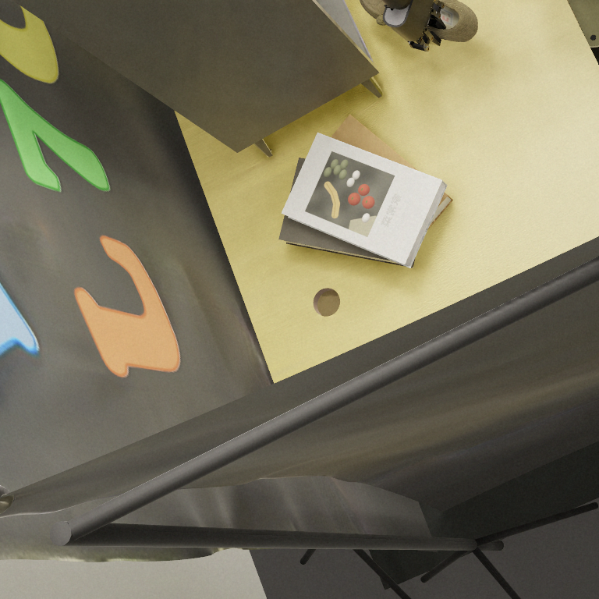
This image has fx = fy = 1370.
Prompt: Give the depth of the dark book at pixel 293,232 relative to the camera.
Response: 2.61 m

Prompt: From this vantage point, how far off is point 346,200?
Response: 2.54 m

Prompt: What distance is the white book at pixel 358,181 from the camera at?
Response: 2.54 m

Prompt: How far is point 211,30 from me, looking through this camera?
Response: 2.19 m

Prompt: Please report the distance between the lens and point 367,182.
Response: 2.53 m

